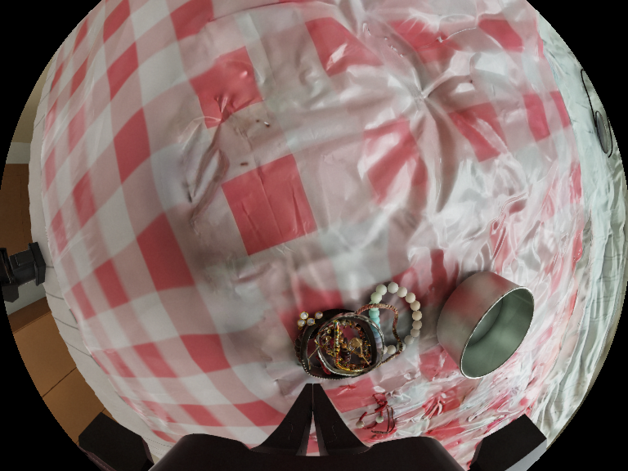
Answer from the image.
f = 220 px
(1) Out of pixel column 274, row 428 and the braided bracelet at column 354, row 340, which is closer in?
A: pixel column 274, row 428 B: the braided bracelet at column 354, row 340
Solution: B
(2) What distance is pixel column 121, row 200 from the camera at?
A: 8 centimeters B: 32 centimeters C: 16 centimeters
Solution: C
(3) what depth is the black studded bracelet at column 303, row 351 at
A: 8 centimeters B: 17 centimeters C: 35 centimeters D: 72 centimeters
Solution: B
(4) How far is the black studded bracelet at column 303, row 351 away from the open metal tin at column 463, row 329?
A: 7 centimeters B: 14 centimeters
Solution: B
